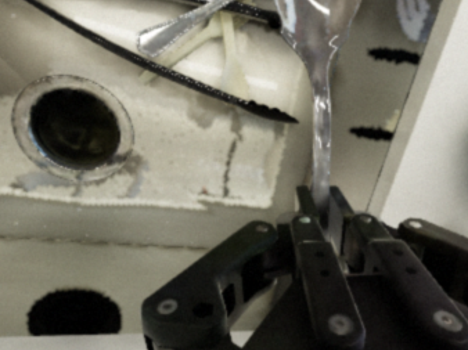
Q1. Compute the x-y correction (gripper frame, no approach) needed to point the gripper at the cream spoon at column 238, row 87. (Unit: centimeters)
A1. 5.4 cm left; 4.4 cm up

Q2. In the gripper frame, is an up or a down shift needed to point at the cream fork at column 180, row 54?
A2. up

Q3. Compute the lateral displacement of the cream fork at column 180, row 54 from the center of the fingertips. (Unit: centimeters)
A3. 11.3 cm left

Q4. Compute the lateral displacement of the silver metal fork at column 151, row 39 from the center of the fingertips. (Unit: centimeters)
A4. 13.0 cm left

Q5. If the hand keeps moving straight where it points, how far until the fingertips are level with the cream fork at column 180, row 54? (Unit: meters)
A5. 0.200 m

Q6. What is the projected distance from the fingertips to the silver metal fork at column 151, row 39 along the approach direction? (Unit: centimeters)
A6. 16.3 cm

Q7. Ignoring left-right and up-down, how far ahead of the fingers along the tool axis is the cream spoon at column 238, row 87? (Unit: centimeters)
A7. 21.8 cm

